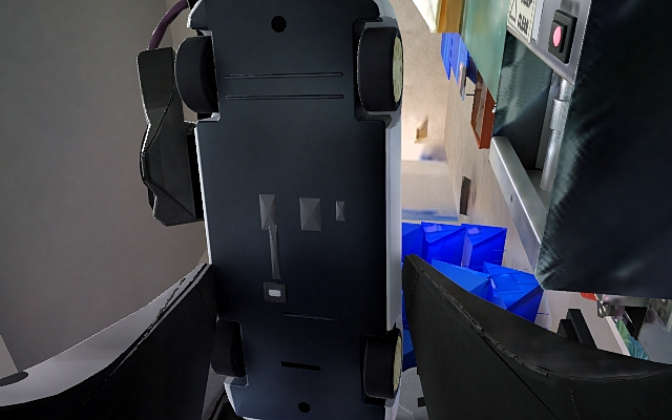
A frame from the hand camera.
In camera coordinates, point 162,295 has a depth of one hundred fourteen millimetres.
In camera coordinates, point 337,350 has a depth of one hundred thirty-nine millimetres.
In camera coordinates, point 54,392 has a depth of sixty-five millimetres.
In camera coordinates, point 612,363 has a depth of sixty-six millimetres.
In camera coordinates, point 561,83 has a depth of two hundred twenty-six millimetres.
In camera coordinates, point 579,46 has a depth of one hundred sixty-three millimetres.
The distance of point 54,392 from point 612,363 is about seventy-two millimetres.
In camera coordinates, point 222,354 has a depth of one hundred forty-five millimetres.
